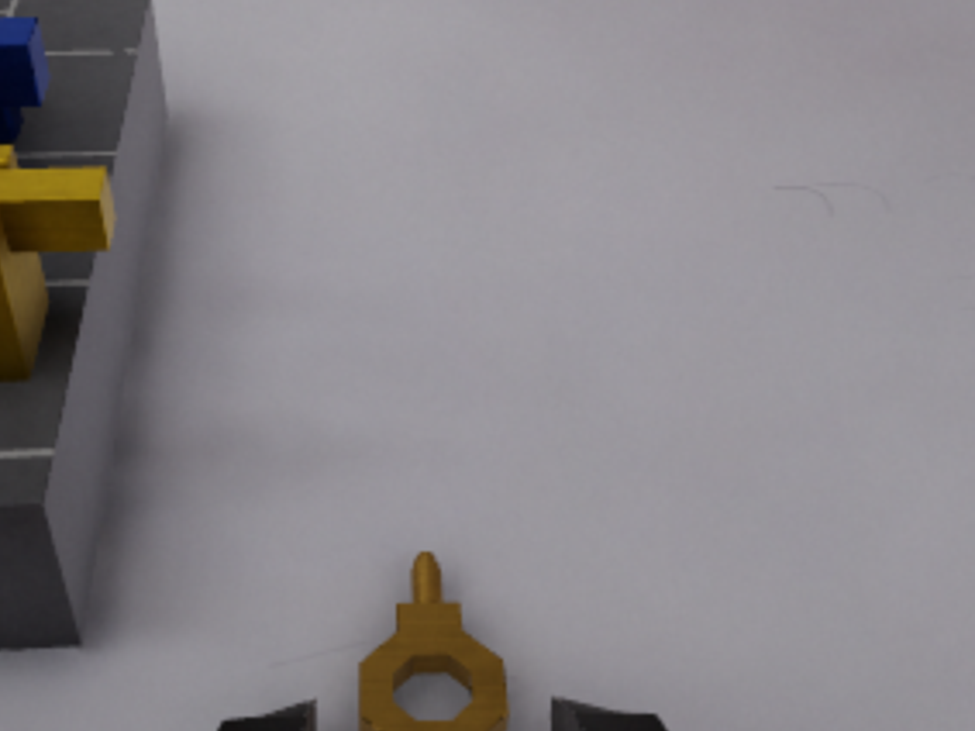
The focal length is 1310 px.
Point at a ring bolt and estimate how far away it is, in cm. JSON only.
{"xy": [473, 663], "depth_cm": 23.5}
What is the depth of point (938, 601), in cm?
25.3
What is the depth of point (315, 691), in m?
0.238
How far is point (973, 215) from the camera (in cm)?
34.9
